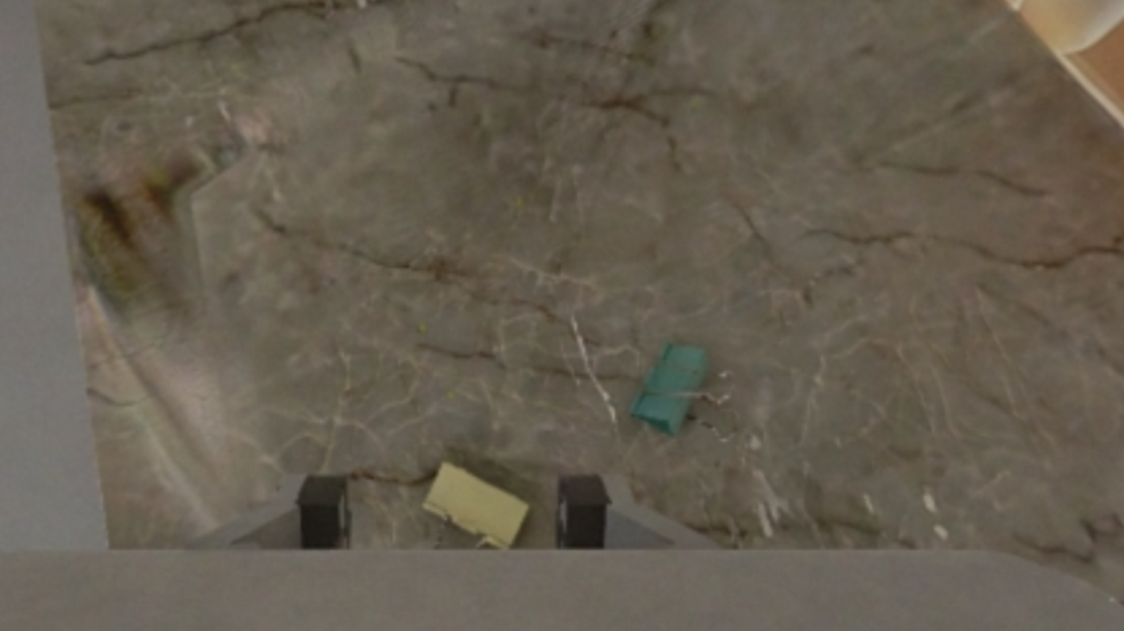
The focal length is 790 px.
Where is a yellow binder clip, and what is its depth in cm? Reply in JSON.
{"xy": [505, 518], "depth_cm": 40.8}
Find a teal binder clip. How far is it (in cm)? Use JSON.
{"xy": [692, 364], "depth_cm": 44.2}
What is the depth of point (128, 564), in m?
0.124
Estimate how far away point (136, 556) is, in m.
0.127
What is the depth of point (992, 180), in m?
0.525
